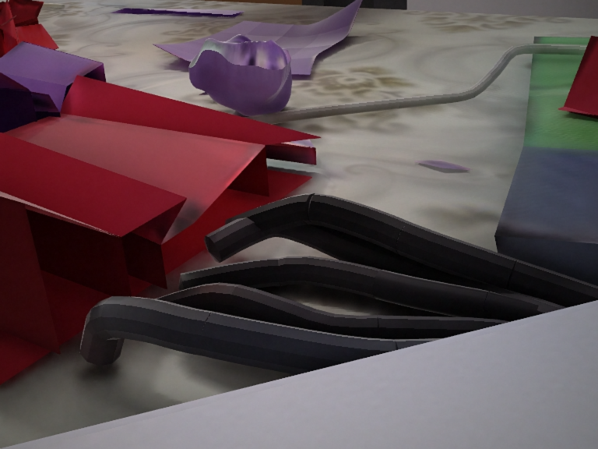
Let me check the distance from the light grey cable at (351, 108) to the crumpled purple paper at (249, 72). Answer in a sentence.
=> The light grey cable at (351, 108) and the crumpled purple paper at (249, 72) sit about 0.057 meters from each other.
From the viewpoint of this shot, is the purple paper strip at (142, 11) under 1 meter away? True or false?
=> True
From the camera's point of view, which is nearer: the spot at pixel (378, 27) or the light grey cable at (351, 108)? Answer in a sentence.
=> Looking at the spot at pixel (378, 27) and the light grey cable at (351, 108), the camera sits closer to the light grey cable at (351, 108).
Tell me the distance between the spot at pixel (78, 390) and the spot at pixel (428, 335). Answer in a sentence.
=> The distance of the spot at pixel (78, 390) from the spot at pixel (428, 335) is about 0.087 meters.
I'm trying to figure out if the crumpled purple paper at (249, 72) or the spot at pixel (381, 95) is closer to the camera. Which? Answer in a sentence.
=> From the camera's viewpoint, the closer of the crumpled purple paper at (249, 72) and the spot at pixel (381, 95) is the crumpled purple paper at (249, 72).
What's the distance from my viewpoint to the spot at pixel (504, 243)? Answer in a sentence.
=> Measured from the camera, the spot at pixel (504, 243) is 0.190 meters away.
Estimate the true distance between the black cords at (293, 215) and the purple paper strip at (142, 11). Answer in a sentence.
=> Measured point to point, the black cords at (293, 215) and the purple paper strip at (142, 11) are 0.576 meters apart.
